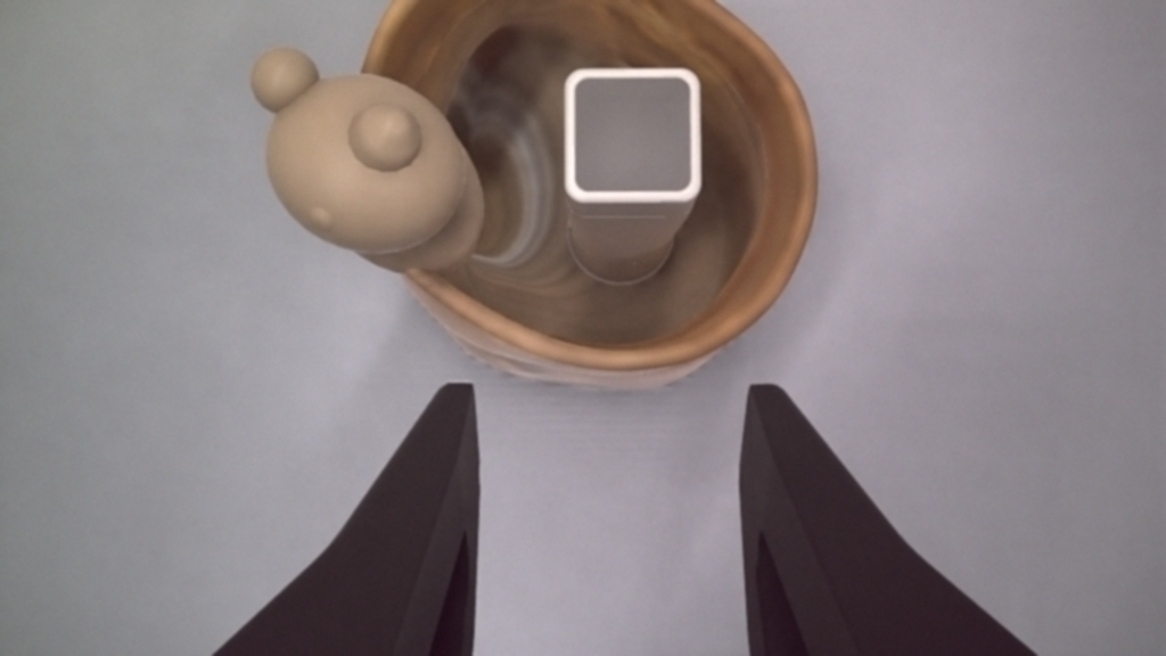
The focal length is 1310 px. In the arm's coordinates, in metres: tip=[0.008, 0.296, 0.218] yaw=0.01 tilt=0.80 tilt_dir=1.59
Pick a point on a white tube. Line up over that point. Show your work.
White tube: pixel (633, 146)
Where the gripper would land: (605, 428)
Error right in the image ~ 0.003 m
Error up in the image ~ 0.044 m
Image right, in the arm's axes = (cos(yaw), sin(yaw)) = (cos(0.01), sin(0.01)) = (1.000, 0.010)
Image up, in the arm's axes = (-sin(yaw), cos(yaw)) = (-0.010, 1.000)
Move = error right * image right + error up * image up = 0.003 * (1.000, 0.010) + 0.044 * (-0.010, 1.000) = (0.003, 0.044) m
New position = tip + move = (0.008, 0.296) + (0.003, 0.044) = (0.011, 0.340) m
Length of the move = sqrt(0.003**2 + 0.044**2) = 0.044 m
Lined up before the move (within 0.02 m)? 0.044 >= 0.02, so no
